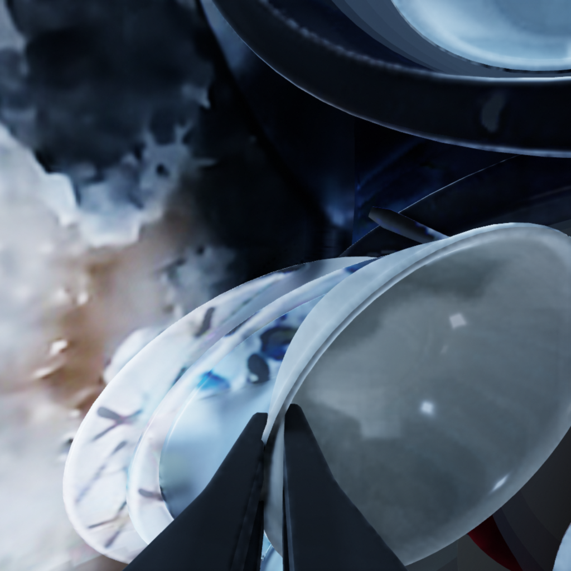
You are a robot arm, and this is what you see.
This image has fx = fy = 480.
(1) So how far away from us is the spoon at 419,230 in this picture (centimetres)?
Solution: 21.2 centimetres
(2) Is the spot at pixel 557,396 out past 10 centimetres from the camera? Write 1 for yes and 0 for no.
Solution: 1
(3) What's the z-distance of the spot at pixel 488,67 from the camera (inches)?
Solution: 6.3 inches
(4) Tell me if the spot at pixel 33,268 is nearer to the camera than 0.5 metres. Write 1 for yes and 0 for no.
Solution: 1
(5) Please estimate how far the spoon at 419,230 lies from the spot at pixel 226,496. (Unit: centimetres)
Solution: 16.4 centimetres
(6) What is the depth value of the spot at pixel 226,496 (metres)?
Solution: 0.075 metres
